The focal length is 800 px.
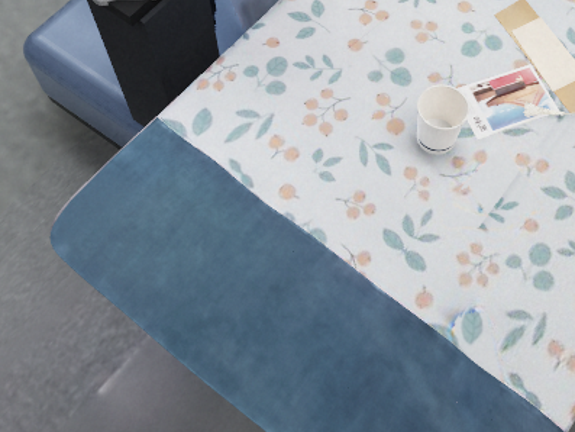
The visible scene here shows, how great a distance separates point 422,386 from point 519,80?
496 mm

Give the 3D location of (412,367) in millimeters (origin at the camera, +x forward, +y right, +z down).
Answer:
(1039, 160, 193)

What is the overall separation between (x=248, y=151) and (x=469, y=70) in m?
0.37

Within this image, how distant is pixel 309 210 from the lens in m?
1.13

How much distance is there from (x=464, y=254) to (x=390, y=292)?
117mm

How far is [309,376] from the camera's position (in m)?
1.04

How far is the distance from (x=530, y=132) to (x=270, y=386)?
52.6 cm

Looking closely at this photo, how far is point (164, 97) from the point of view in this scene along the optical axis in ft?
4.86

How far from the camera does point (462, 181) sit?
1142 millimetres

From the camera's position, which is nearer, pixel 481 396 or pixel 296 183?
pixel 481 396

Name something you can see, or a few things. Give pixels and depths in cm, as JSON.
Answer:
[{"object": "bookmark", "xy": [551, 70], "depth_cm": 121.1}, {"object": "white paper cup", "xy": [448, 100], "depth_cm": 113.6}, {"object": "postcard", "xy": [497, 106], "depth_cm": 118.8}]

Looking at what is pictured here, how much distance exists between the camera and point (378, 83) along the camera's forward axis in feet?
3.98

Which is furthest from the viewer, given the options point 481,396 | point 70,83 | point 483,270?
point 70,83

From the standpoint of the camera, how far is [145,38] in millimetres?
1318

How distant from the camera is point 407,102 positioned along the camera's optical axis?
1198mm

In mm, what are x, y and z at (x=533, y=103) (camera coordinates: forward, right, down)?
(1189, 375, -170)

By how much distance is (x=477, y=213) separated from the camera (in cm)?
112.1

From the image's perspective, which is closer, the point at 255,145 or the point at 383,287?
the point at 383,287
